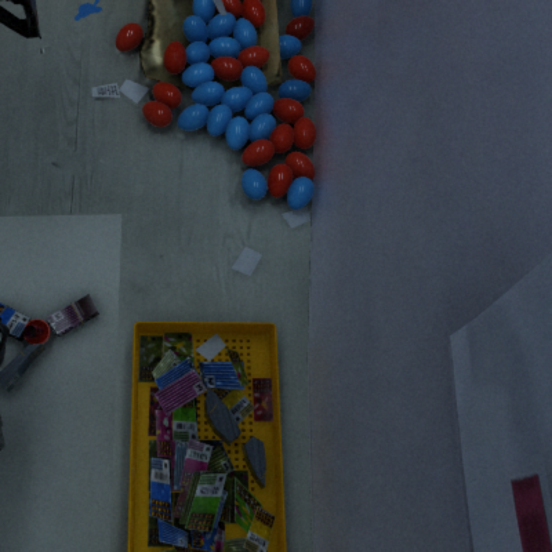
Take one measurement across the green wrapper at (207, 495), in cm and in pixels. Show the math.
Physical size: about 5.4 cm
Edge pixels: (198, 529), (213, 473)
Size in the image = sqrt((213 - 198)^2 + (529 - 473)^2) = 58 px
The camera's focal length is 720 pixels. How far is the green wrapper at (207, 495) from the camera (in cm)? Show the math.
Distance from the camera = focal length * physical size / size in the image = 720 * 5.4 / 58 = 67.0 cm
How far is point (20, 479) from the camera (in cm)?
71.9
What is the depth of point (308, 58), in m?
0.883
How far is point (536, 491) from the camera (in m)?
0.306
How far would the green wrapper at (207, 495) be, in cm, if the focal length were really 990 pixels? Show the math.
Distance from the camera = focal length * physical size / size in the image = 990 * 5.4 / 58 = 92.2 cm
